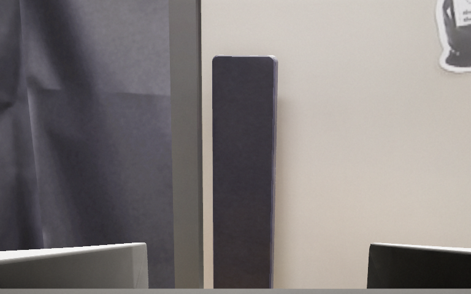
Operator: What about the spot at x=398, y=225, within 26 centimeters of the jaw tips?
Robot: yes
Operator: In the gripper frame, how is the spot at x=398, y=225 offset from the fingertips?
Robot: right by 7.5 centimeters, down by 3.2 centimeters, forward by 11.3 centimeters
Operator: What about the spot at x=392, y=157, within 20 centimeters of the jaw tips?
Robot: yes
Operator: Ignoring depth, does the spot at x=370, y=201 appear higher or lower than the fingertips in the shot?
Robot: higher
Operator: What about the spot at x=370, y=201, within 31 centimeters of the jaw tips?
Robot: yes
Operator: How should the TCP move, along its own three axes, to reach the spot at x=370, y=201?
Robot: right by 6.2 centimeters, down by 2.1 centimeters, forward by 11.8 centimeters
